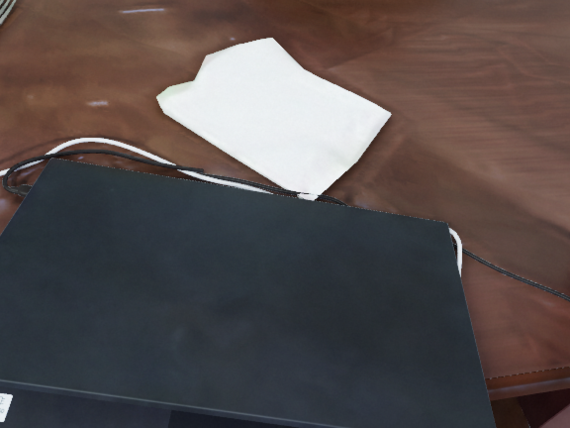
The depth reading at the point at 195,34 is 708 mm.
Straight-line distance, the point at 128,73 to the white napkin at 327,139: 195 mm.
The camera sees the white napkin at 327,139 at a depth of 638 mm.
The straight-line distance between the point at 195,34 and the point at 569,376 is 465 mm.
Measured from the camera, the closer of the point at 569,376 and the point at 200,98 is the point at 569,376.
